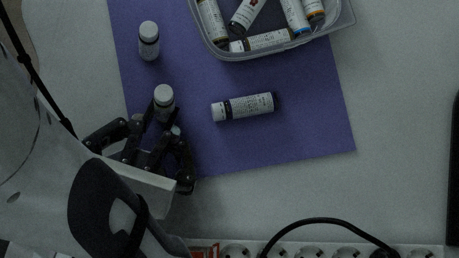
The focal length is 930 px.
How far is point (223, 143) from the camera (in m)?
1.100
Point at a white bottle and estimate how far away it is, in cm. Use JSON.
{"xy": [244, 12], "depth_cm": 111.9}
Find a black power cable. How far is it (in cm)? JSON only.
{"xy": [276, 237], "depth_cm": 99.4}
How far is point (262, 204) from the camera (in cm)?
108.5
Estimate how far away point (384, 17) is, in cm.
116.3
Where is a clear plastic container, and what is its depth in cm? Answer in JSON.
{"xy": [339, 10], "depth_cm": 109.1}
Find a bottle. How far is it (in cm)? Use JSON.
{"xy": [149, 52], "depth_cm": 108.6}
